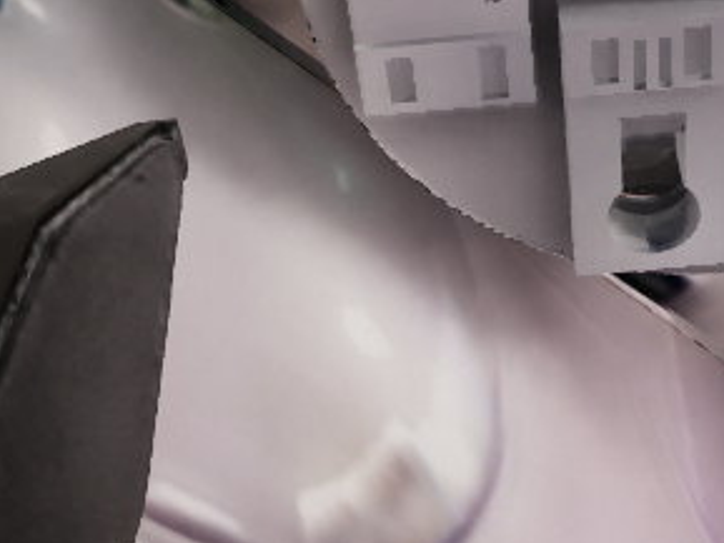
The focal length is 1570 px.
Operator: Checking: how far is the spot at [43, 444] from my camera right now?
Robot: 104 mm
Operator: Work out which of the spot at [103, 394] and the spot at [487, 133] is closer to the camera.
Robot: The spot at [103, 394]
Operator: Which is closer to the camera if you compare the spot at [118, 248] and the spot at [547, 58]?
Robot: The spot at [118, 248]
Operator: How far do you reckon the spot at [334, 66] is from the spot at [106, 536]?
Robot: 91 mm
